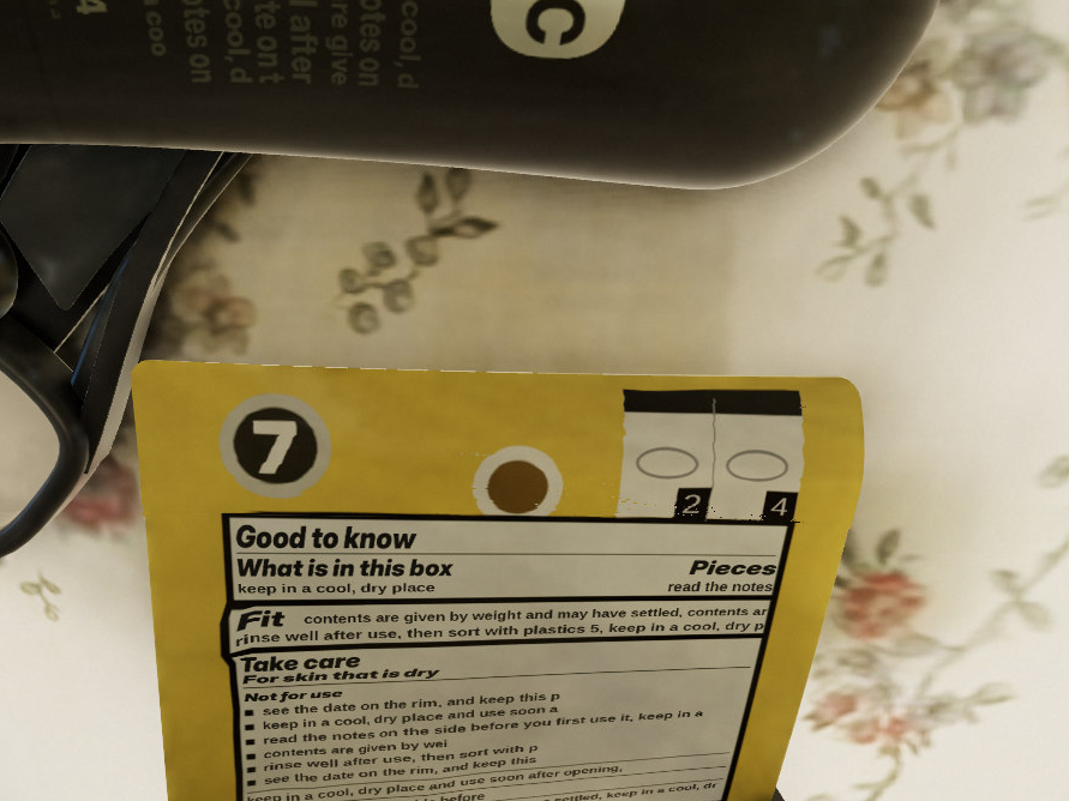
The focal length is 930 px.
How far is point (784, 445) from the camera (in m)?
0.099
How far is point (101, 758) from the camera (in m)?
0.195
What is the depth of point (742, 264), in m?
0.141
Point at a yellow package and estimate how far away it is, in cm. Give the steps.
Position in the image: (498, 718)
Opposite edges: (154, 639), (814, 654)
Size in the image = sqrt((814 - 154)^2 + (654 - 639)^2) = 660 px
Actual size ≈ 7.8 cm
Depth = focal length * actual size / size in the image = 930 * 7.8 / 660 = 11.0 cm
